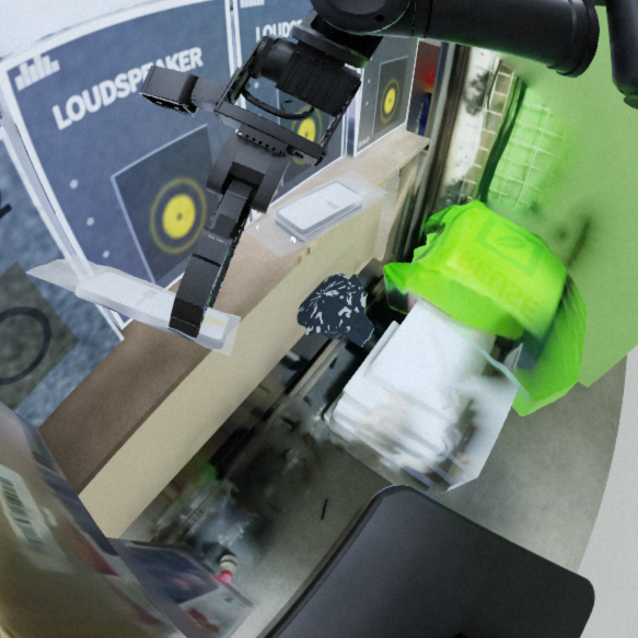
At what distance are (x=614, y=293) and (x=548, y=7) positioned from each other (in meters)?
0.988

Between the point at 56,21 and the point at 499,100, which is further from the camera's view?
the point at 499,100

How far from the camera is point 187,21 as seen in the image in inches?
11.77

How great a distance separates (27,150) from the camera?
24.4 cm

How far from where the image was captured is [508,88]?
0.677 meters

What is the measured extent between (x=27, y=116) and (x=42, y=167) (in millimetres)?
60

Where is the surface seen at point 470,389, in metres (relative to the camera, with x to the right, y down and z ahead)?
(0.348, 0.161, 0.764)

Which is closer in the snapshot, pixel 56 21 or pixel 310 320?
pixel 56 21

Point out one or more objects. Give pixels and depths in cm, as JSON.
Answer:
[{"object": "green bag", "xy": [528, 310], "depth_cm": 73.9}]

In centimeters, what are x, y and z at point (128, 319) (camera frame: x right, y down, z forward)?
(-28.9, 0.0, 49.1)

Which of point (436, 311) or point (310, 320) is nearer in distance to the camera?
point (436, 311)

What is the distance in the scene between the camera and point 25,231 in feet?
0.887

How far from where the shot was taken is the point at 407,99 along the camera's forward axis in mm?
858

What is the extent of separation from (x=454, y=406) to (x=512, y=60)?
0.841 metres

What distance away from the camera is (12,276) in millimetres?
277

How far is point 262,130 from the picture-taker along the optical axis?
10.11 inches

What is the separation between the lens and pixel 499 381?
0.777 m

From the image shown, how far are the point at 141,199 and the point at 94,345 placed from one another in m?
0.211
